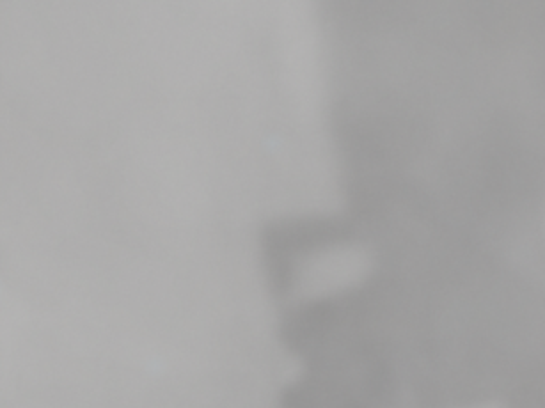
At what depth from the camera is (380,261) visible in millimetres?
238

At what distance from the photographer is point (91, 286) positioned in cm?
22.2

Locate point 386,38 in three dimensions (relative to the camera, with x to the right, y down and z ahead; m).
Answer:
(0.027, -0.039, 0.227)

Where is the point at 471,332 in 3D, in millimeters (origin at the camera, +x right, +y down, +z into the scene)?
(51, 33, 248)

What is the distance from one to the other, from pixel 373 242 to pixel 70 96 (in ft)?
0.257

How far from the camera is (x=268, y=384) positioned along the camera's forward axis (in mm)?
237

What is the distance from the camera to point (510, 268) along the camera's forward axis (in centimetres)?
24.7

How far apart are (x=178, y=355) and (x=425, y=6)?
0.100 meters

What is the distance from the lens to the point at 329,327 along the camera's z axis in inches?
9.38

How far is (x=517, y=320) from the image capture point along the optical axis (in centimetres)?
25.1

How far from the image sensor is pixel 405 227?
238 mm

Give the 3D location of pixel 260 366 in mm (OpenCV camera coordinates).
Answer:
(-3, 39, 236)

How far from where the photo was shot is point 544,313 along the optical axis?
0.828ft

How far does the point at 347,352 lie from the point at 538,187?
64 mm

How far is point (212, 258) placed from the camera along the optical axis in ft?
0.746

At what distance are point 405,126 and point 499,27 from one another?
0.110 ft
